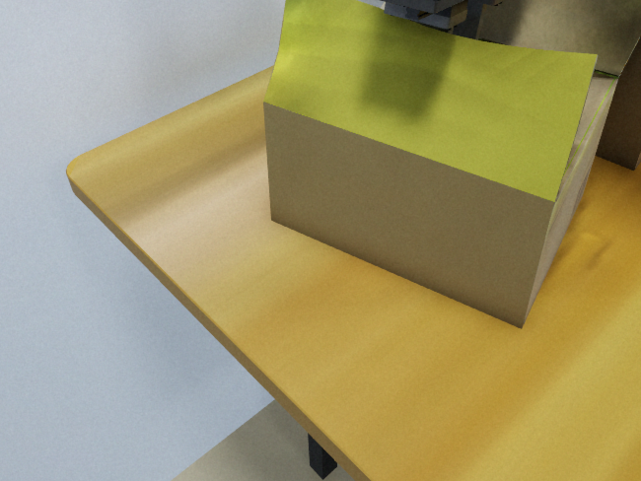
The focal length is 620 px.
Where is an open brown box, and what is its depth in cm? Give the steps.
Position in the image: (449, 209)
Endpoints: (282, 25), (595, 151)
Span in pixels = sqrt((595 - 282)**2 + (151 - 25)**2) = 337 px
Actual span ~ 20.5 cm
Distance = focal length * actual span / span in pixels = 620 * 20.5 / 337 = 37.7 cm
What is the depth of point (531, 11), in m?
0.448
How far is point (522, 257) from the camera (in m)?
0.354
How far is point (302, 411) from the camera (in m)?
0.352
